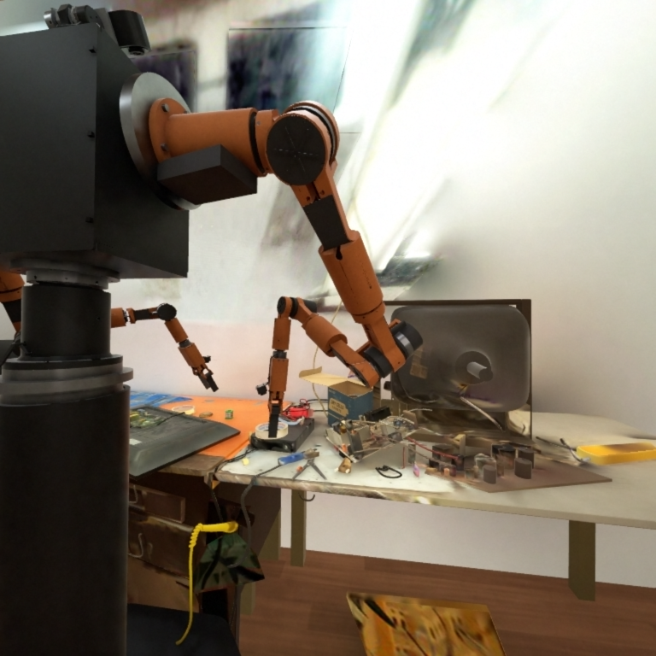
From where the picture was taken, the circuit board chassis located at (355,445) is about 730 mm away.
In camera coordinates, point (213,174) has a depth of 357 mm.
From the camera's viewpoint, the closer of point (124,532) and point (79,545) is point (79,545).
In this photo, of point (84,428) and point (139,34), the one closer to the camera is point (84,428).
As the crow flies, point (42,544) to the circuit board chassis located at (355,445) is 575 mm.
The estimated depth of point (461,306) from the camera is 996 mm.
Point (42,544) is at a depth of 361 mm.
